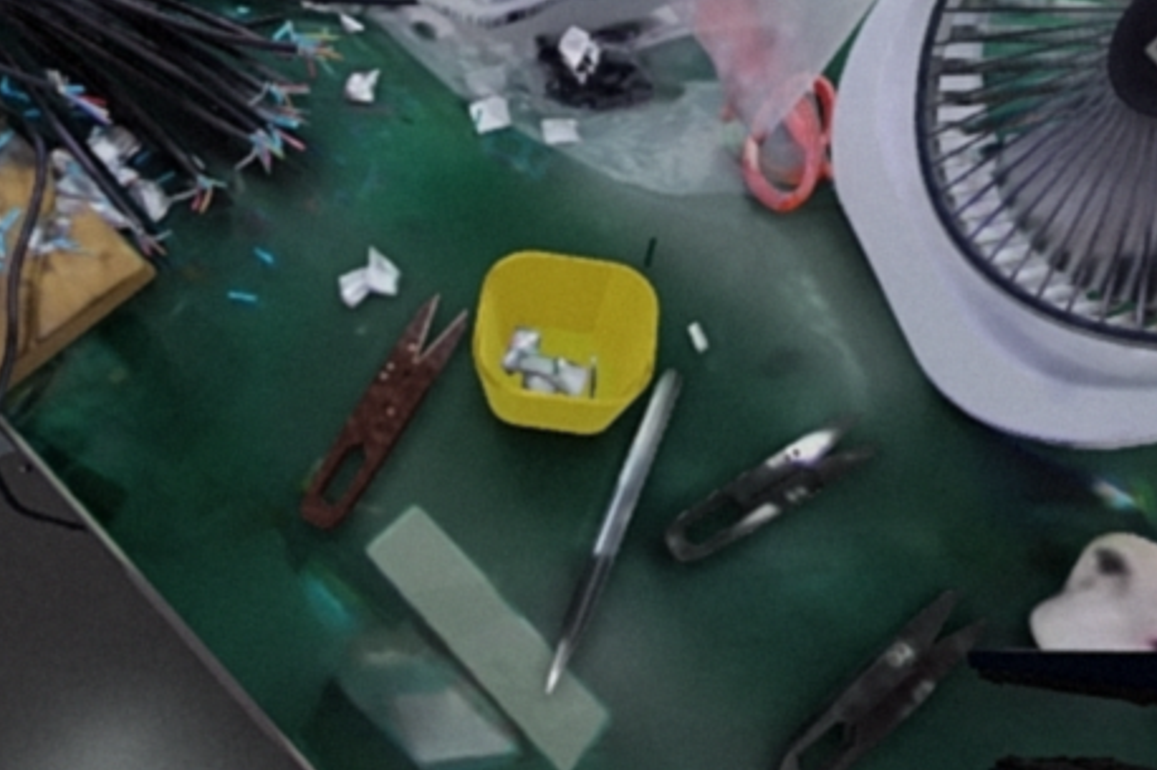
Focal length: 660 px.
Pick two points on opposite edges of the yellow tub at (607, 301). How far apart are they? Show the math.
Real size ≈ 6.0 cm
Opposite edges: (475, 330), (653, 356)
Apparent size = sqrt((653 - 475)^2 + (356 - 330)^2) = 180 px
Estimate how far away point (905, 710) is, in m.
0.23
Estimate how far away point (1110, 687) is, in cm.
11.2
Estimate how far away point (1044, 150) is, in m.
0.23
